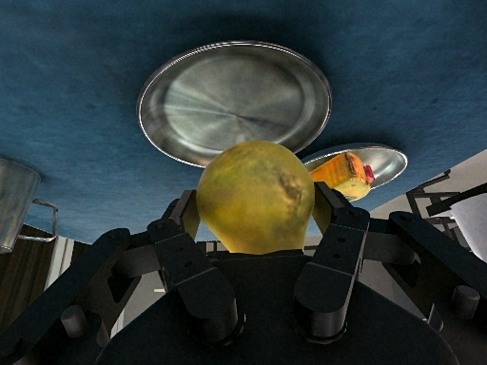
Shift needed to aim at the silver metal pouring kettle seen at (12, 204), excluding any forward motion? Answer: Left by 21.6 cm; down by 3.4 cm
would 7 cm of forward travel leave the gripper short of the metal plate seen at (194, 86)
Write 1 for yes and 0 for no. Answer: 0
How far above or below the gripper's pointing line is the metal plate seen at (194, 86) in the wrist camera image? Answer: Up by 6.6 cm
Along the direction of approach, how far does the silver metal pouring kettle seen at (12, 204) lie ahead of the tips? Answer: 5.9 cm
Estimate how far the metal plate seen at (194, 86) sits to the left or right of the gripper tips. Answer: Left by 3.9 cm
